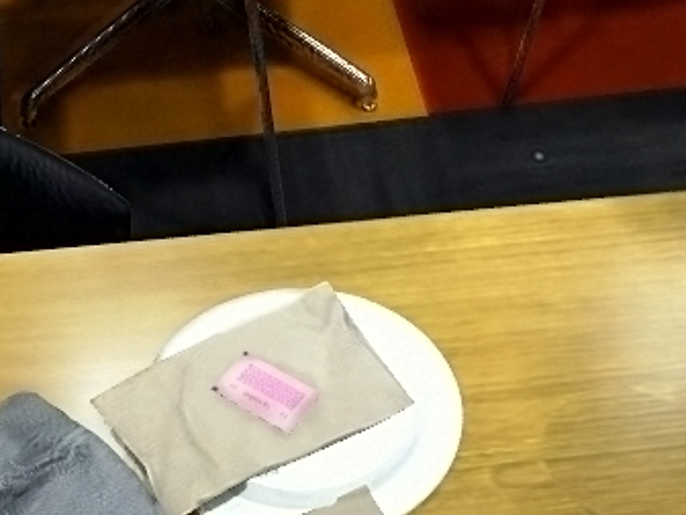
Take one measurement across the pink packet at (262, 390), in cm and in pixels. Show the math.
Real size ~ 5.5 cm
Edge pixels: (226, 370), (306, 414)
Apparent size = sqrt((306 - 226)**2 + (414 - 370)**2) = 91 px
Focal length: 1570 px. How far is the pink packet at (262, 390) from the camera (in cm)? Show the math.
Depth = focal length * real size / apparent size = 1570 * 5.5 / 91 = 94.9 cm
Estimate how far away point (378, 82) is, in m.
2.286
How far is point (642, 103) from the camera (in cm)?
223.8
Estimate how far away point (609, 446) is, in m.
0.905
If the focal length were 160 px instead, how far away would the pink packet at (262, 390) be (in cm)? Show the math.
Depth = focal length * real size / apparent size = 160 * 5.5 / 91 = 9.7 cm
